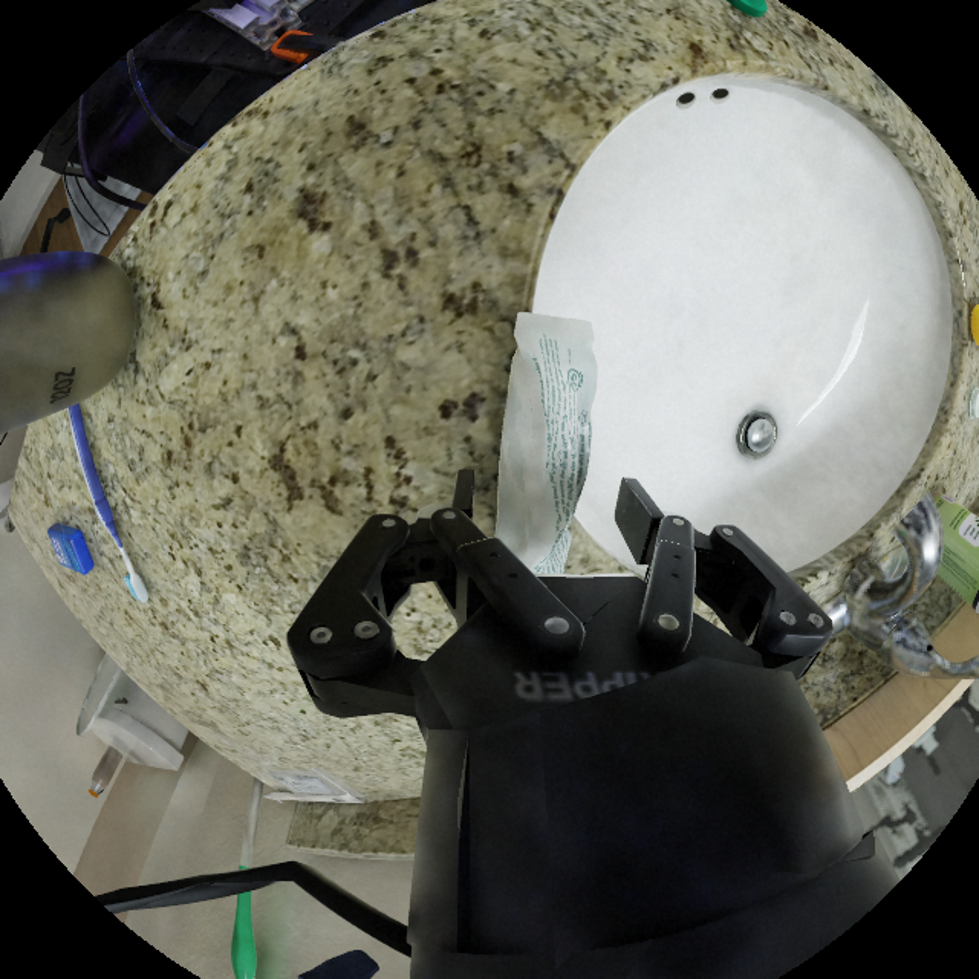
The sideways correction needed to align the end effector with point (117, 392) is 10.0 inches to the left.
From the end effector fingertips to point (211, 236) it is 8.2 inches.
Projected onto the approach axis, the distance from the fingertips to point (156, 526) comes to 0.4 inches.
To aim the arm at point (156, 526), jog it 9.8 inches to the left and 1.3 inches down.
